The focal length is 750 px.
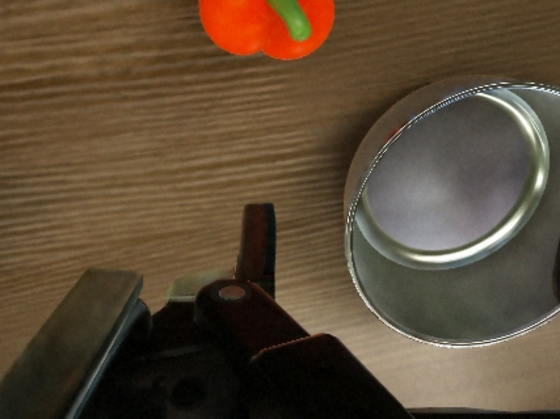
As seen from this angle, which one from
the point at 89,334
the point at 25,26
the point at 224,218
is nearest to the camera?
the point at 89,334

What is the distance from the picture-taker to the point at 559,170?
1.102 feet

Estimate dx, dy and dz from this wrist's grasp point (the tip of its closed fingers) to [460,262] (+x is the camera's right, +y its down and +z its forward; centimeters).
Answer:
(5.5, 2.0, 18.5)

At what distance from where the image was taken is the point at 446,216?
13.69 inches

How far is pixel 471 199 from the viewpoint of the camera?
346mm

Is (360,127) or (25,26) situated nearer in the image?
(25,26)

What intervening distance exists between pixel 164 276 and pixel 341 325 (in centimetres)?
9.0

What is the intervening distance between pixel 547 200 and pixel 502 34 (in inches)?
3.19

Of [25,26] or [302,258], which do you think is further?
[302,258]

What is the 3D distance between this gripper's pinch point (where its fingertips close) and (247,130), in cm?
15.5

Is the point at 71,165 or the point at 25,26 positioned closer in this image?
the point at 25,26

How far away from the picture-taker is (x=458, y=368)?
1.285ft

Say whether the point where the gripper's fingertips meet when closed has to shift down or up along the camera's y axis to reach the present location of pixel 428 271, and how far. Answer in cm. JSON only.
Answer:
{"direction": "down", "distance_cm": 2.4}

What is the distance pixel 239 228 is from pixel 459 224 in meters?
0.103

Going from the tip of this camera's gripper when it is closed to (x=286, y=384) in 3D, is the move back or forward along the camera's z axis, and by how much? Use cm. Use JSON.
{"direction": "back", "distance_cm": 7.9}

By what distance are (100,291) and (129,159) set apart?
0.672 feet

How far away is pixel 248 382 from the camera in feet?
0.337

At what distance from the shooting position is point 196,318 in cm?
11.9

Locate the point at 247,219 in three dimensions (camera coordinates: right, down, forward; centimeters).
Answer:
(-0.7, 0.2, 15.2)

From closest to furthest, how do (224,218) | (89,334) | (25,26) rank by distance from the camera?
1. (89,334)
2. (25,26)
3. (224,218)

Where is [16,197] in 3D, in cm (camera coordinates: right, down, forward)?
(-10.9, -0.5, 31.2)

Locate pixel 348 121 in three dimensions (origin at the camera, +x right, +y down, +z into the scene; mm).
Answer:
(29, -38, 320)

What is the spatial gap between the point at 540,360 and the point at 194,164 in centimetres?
21.6

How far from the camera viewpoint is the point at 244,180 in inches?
12.78

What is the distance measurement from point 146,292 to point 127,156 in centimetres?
6.7

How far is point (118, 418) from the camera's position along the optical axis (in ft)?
0.379

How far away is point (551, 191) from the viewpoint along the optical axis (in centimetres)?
34.2
